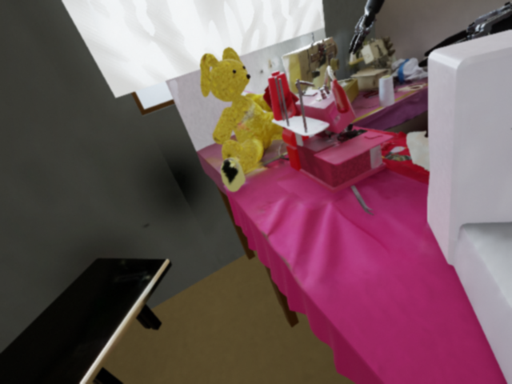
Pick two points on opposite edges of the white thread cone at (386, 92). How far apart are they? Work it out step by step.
Real span: about 11.4 cm
Opposite edges: (385, 75), (387, 106)
Apparent span = sqrt((387 - 385)^2 + (106 - 75)^2) = 31 px
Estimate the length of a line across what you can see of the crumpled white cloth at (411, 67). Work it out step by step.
Real span: about 9.6 cm
Opposite edges: (409, 60), (416, 80)
Apparent span = sqrt((416 - 409)^2 + (80 - 60)^2) = 21 px
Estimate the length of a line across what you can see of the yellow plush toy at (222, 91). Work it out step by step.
Real span: about 36.9 cm
Opposite edges: (202, 55), (261, 158)
Apparent span = sqrt((261 - 202)^2 + (158 - 55)^2) = 119 px
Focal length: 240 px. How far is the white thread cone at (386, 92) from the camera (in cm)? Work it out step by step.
Distance from the camera = focal length * real span / apparent span = 240 * 11.4 / 31 = 88.3 cm
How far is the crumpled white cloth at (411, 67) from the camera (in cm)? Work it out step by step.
Distance from the camera = focal length * real span / apparent span = 240 * 9.6 / 21 = 109.7 cm
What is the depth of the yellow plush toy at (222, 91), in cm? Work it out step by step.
Distance from the camera = focal length * real span / apparent span = 240 * 36.9 / 119 = 74.4 cm
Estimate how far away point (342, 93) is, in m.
0.489
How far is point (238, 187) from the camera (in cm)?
69.8
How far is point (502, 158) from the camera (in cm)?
24.8
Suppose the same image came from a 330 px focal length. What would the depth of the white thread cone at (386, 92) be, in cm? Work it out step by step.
Distance from the camera = focal length * real span / apparent span = 330 * 11.4 / 31 = 121.4 cm
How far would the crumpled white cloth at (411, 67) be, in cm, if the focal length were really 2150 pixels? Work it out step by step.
Distance from the camera = focal length * real span / apparent span = 2150 * 9.6 / 21 = 982.9 cm
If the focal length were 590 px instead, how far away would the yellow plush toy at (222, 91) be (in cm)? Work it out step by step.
Distance from the camera = focal length * real span / apparent span = 590 * 36.9 / 119 = 182.9 cm
